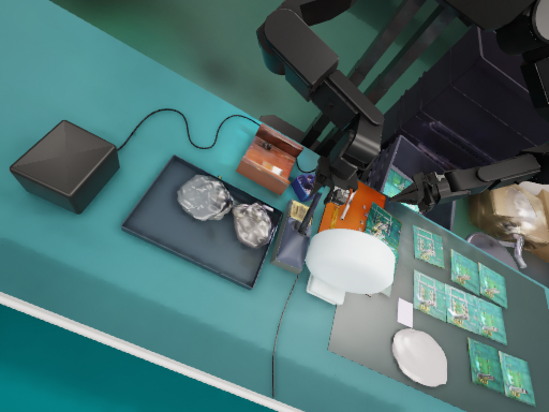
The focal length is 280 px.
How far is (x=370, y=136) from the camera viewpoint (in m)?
0.575

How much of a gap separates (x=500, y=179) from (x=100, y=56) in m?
1.148

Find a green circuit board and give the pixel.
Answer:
(460, 309)

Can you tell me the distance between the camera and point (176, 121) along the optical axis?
2.638 feet

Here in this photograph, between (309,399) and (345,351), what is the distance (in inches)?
5.66

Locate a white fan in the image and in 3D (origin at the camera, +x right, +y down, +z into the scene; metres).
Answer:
(360, 258), at (0.178, 0.107, 0.578)

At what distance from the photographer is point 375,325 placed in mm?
767

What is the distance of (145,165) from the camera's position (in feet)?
2.345

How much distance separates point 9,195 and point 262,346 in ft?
2.047

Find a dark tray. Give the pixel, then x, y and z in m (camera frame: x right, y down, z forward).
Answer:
(158, 221), at (-0.276, 0.037, 0.666)

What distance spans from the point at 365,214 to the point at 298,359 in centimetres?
48.4

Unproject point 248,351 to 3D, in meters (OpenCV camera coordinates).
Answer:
(-0.058, 0.323, 0.624)

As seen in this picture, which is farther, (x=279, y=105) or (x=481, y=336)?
(x=279, y=105)

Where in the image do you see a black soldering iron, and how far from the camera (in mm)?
(310, 209), 722 mm

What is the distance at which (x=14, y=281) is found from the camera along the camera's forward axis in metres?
0.525

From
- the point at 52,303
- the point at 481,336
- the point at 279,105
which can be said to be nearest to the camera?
the point at 52,303

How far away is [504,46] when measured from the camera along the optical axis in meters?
0.708

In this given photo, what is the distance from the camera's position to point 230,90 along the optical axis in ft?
6.410

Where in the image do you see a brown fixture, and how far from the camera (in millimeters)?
[264, 159], 845 millimeters

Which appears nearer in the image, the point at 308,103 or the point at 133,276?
the point at 133,276

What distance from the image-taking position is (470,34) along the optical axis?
1403mm

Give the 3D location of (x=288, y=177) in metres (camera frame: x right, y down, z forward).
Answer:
(0.045, -0.088, 0.872)

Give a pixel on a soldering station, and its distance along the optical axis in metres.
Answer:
(71,159), 0.562 metres
